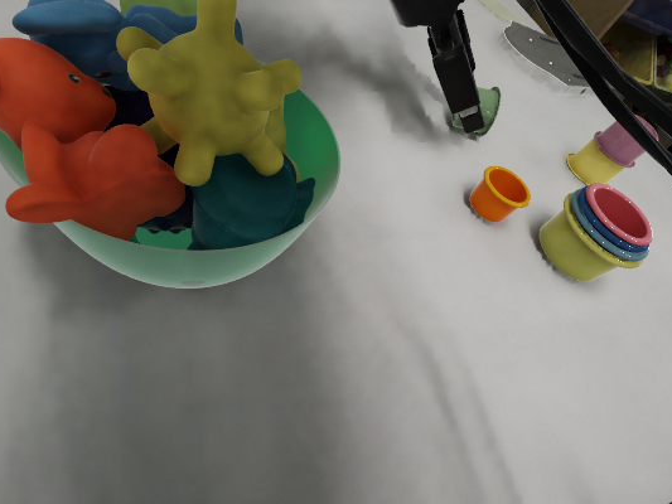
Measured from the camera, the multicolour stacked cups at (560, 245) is 13.2 inches away.
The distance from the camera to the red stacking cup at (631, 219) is 13.2 inches.
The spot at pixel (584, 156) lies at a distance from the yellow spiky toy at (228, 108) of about 18.7 inches.
